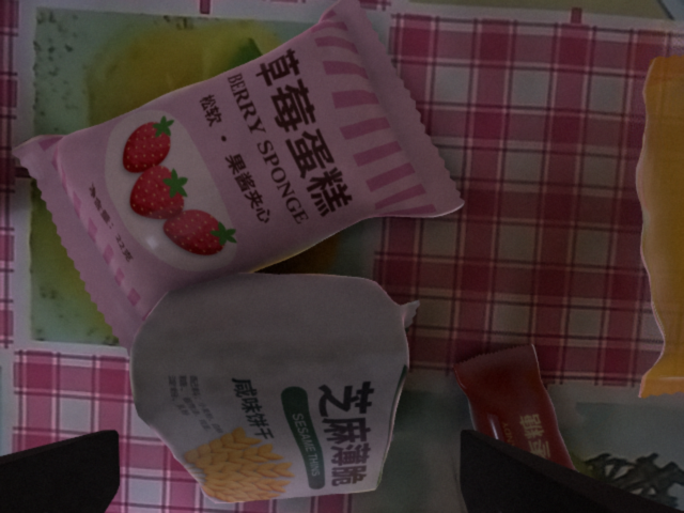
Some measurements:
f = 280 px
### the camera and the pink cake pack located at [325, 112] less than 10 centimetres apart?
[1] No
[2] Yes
[2] Yes

